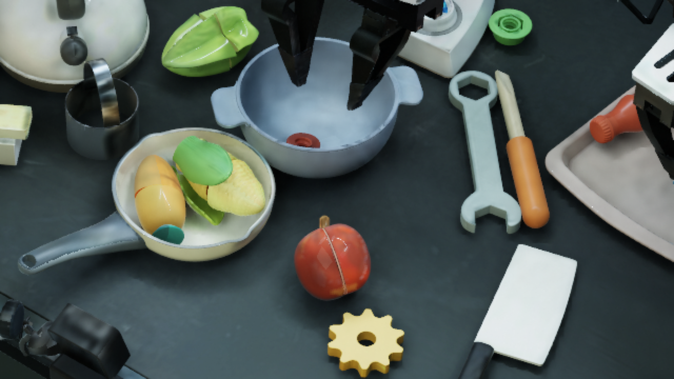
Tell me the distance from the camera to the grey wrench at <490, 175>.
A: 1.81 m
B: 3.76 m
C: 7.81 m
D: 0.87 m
A: 1.81 m
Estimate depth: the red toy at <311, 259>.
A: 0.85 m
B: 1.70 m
B: 1.70 m
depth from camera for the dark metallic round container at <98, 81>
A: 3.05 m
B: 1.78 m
B: 1.78 m
